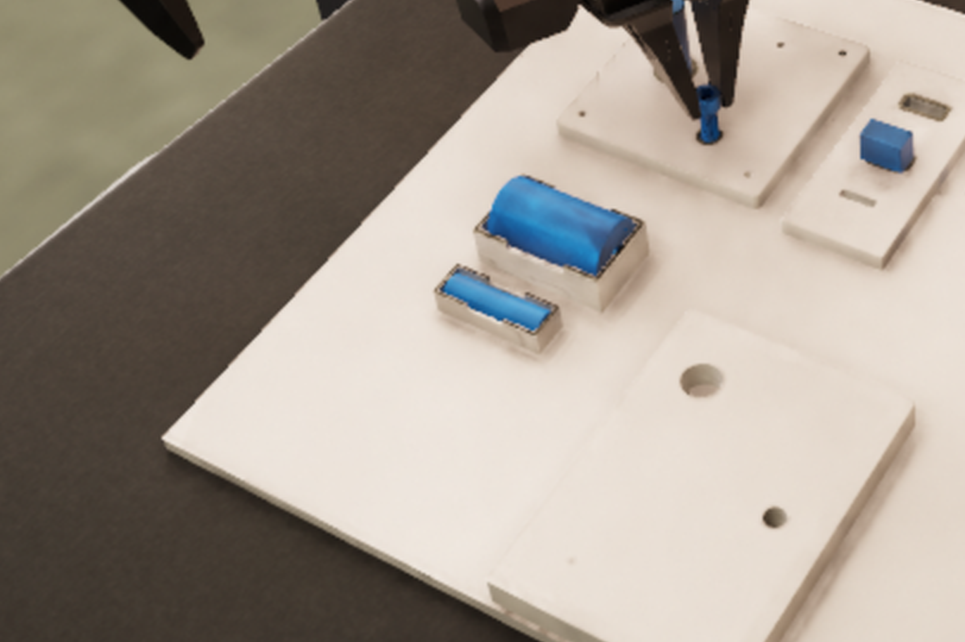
**Question:** Before I go further, how long is the large blue cylinder located at (535, 210)?
**Answer:** 5.9 cm

**Question:** What's the large blue cylinder located at (535, 210)'s width?
**Answer:** 3.1 cm

**Question:** What's the straight distance from the large blue cylinder located at (535, 210) over to the thin blue cylinder located at (474, 288)?
**Answer:** 4.3 cm

**Question:** Looking at this photo, what's the depth of the large blue cylinder located at (535, 210)?
**Answer:** 87.4 cm

